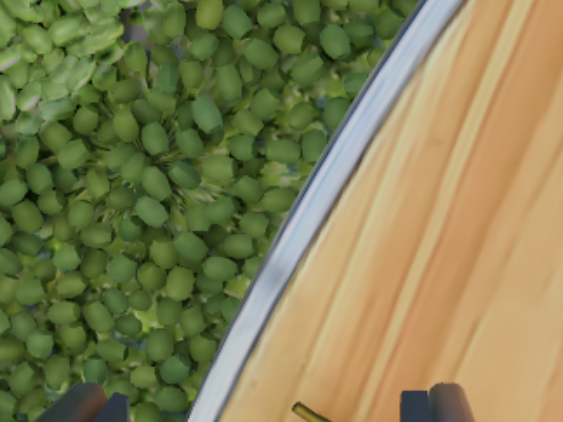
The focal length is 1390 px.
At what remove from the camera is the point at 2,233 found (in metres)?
0.574

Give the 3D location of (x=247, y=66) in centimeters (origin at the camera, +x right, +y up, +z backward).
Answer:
(-1.3, 5.7, -54.9)

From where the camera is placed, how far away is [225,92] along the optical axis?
548 millimetres

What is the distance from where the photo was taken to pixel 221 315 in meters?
0.573

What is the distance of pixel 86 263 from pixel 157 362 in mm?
50

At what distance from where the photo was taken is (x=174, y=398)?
57.6 cm

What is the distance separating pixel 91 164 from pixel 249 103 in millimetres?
72

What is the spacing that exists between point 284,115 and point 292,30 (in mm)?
35

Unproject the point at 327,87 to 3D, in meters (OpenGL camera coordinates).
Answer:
(0.018, 0.049, -0.548)

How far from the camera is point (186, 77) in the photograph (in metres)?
0.552

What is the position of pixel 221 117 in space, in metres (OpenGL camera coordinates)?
(-0.023, 0.037, -0.552)

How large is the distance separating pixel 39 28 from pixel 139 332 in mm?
130

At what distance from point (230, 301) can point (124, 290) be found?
4.6 centimetres

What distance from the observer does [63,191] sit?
579mm

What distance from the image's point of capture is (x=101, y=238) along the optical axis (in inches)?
22.46

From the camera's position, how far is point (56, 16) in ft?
1.854

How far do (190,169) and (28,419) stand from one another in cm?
12.6

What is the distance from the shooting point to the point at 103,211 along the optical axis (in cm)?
57.5
